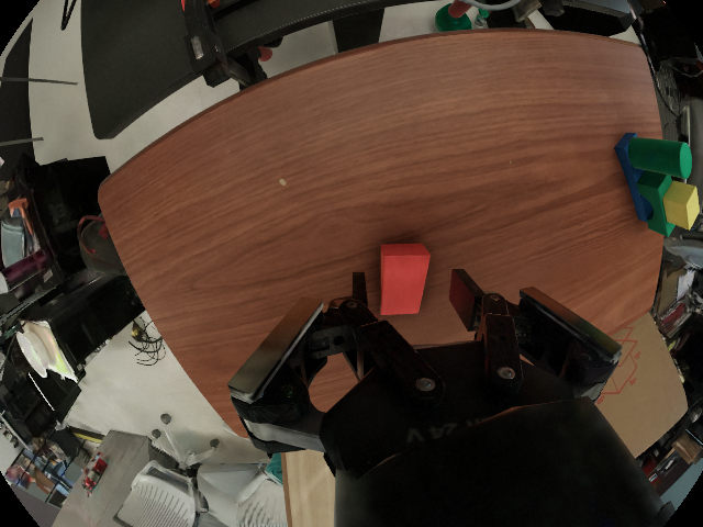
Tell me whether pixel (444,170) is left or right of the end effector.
Going by the photo, right.
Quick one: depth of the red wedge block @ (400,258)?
Roughly 17.9 cm from the viewpoint.
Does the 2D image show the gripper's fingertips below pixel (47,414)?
No.
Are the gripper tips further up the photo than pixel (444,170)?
No.
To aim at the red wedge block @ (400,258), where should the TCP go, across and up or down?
It needs 0.3 cm left and 1.1 cm up.
